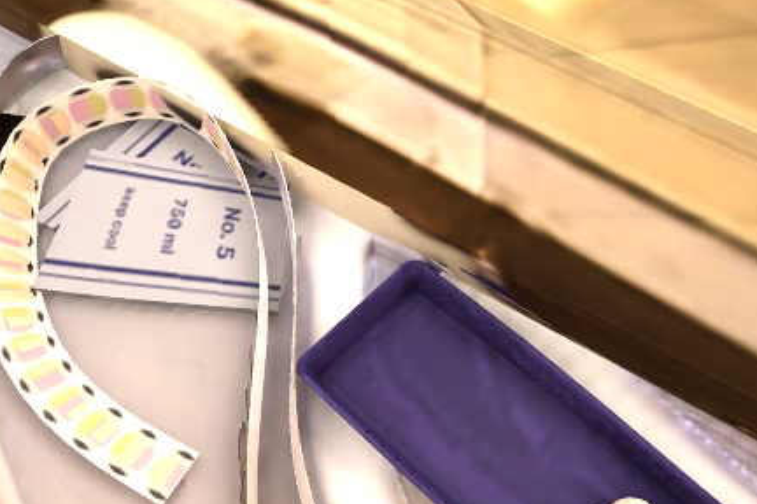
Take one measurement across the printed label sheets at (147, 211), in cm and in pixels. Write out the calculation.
Physical span ≈ 11.1 cm
Endpoints: (47, 203), (287, 223)
Apparent span = √((287 − 47)² + (223 − 203)²) = 241 px
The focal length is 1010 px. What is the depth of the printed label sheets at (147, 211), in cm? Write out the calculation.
Depth = focal length × physical span / apparent span = 1010 × 11.1 / 241 = 46.5 cm
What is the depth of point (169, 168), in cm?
47.6
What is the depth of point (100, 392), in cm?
42.1
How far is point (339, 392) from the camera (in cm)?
42.0
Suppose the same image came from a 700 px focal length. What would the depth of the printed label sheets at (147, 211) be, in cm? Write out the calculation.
Depth = focal length × physical span / apparent span = 700 × 11.1 / 241 = 32.2 cm
